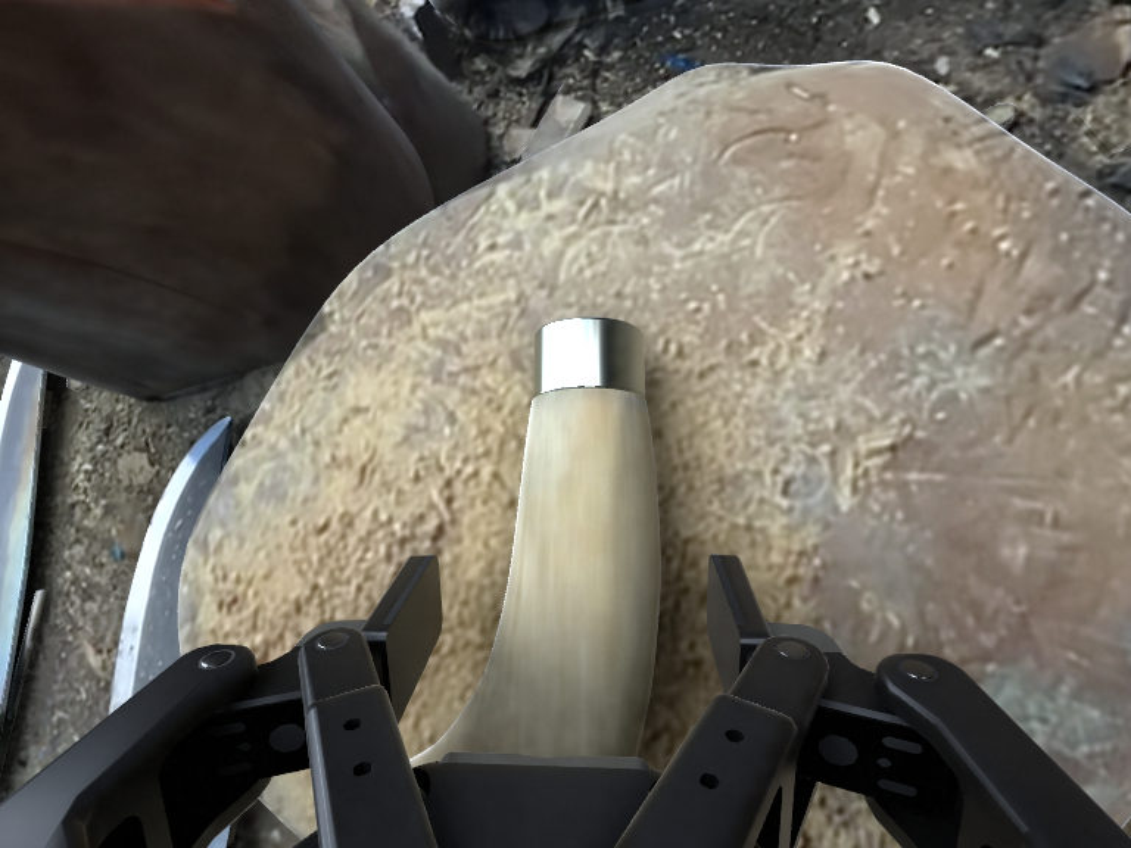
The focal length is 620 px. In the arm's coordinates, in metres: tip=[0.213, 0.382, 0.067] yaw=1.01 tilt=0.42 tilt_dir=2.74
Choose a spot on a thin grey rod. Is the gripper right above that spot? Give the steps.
Thin grey rod: pixel (40, 604)
Spot straight below the gripper: (579, 574)
Gap right in the image ≈ -0.380 m
Gap up in the image ≈ -0.036 m
Image right, in the arm's axes = (cos(yaw), sin(yaw)) = (cos(1.01), sin(1.01)) = (0.532, 0.847)
Image up, in the arm's axes = (-sin(yaw), cos(yaw)) = (-0.847, 0.532)
Move = gap right × image right + gap up × image up = -0.380 × (0.532, 0.847) + (-0.036) × (-0.847, 0.532) = (-0.172, -0.341) m
Target = tip + move = (0.213, 0.382) + (-0.172, -0.341) = (0.041, 0.041) m
Distance to move = √((-0.172)² + (-0.341)²) = 0.382 m
Lined up (within 0.02 m)? 0.382 ≥ 0.02, so no
